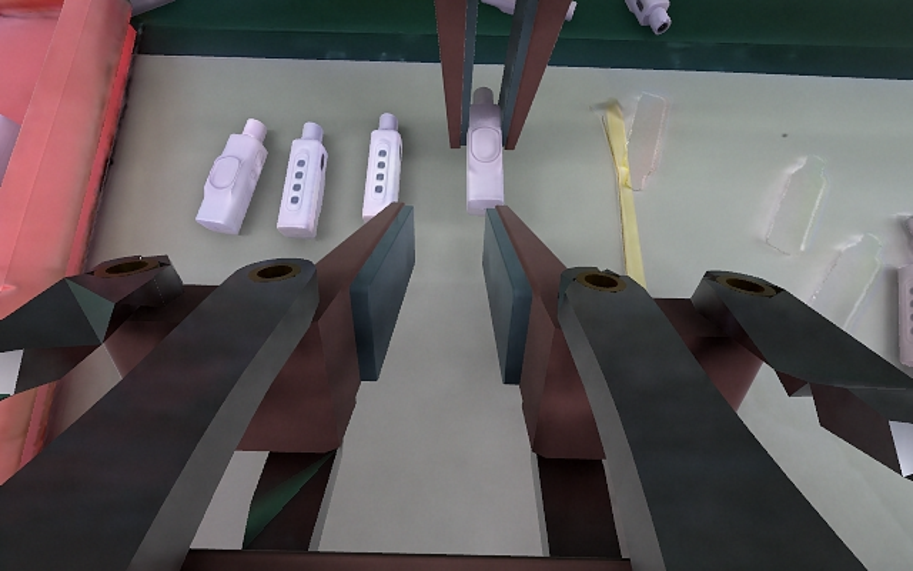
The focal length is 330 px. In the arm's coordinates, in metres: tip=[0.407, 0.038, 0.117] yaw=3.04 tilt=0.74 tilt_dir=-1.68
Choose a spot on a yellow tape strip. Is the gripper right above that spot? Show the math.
Yellow tape strip: pixel (614, 132)
Spot straight below the gripper: (449, 279)
Gap right in the picture ≈ 0.084 m
Gap up in the picture ≈ 0.082 m
Picture right, in the arm's axes = (cos(yaw), sin(yaw)) = (cos(3.04), sin(3.04)) = (-0.995, 0.101)
Picture up, in the arm's axes = (-sin(yaw), cos(yaw)) = (-0.101, -0.995)
Move = gap right * picture right + gap up * picture up = 0.084 * (-0.995, 0.101) + 0.082 * (-0.101, -0.995) = (-0.092, -0.073) m
Goal = tip + move = (0.407, 0.038) + (-0.092, -0.073) = (0.315, -0.035) m
Length of the move = sqrt((-0.092)^2 + (-0.073)^2) = 0.117 m
Lined up (within 0.02 m)? 0.117 >= 0.02, so no
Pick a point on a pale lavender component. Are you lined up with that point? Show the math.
Pale lavender component: pixel (224, 199)
Spot straight below the gripper: (449, 279)
Gap right in the picture ≈ -0.098 m
Gap up in the picture ≈ 0.029 m
Picture right, in the arm's axes = (cos(yaw), sin(yaw)) = (cos(3.04), sin(3.04)) = (-0.995, 0.101)
Picture up, in the arm's axes = (-sin(yaw), cos(yaw)) = (-0.101, -0.995)
Move = gap right * picture right + gap up * picture up = -0.098 * (-0.995, 0.101) + 0.029 * (-0.101, -0.995) = (0.095, -0.039) m
Goal = tip + move = (0.407, 0.038) + (0.095, -0.039) = (0.502, -0.001) m
Length of the move = sqrt(0.095^2 + (-0.039)^2) = 0.103 m
Lined up (within 0.02 m)? 0.103 >= 0.02, so no
